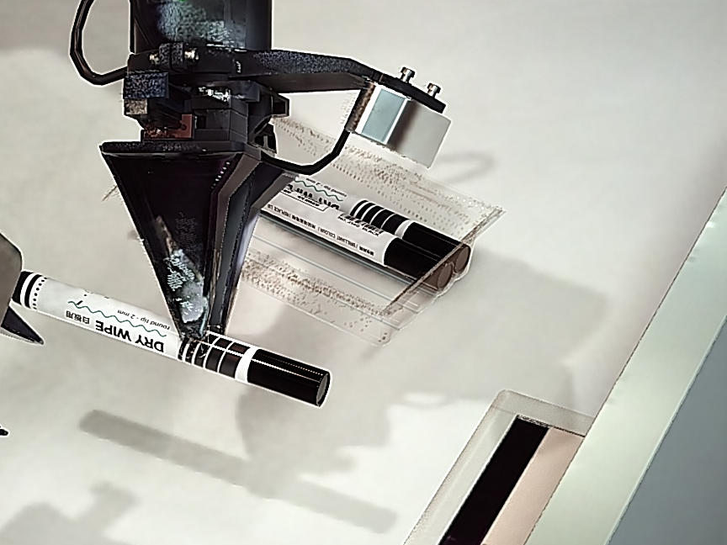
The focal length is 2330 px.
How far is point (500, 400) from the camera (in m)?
1.062
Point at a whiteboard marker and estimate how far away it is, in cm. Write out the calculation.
Location: (63, 299)
Edges: (130, 343), (141, 308)
Span in the image = sqrt((141 - 130)**2 + (343 - 308)**2) = 37 px
Real span ~ 1.5 cm
Depth = focal length * real span / span in the image = 2330 * 1.5 / 37 = 94.5 cm
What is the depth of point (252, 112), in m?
0.962
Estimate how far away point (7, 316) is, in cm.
88.4
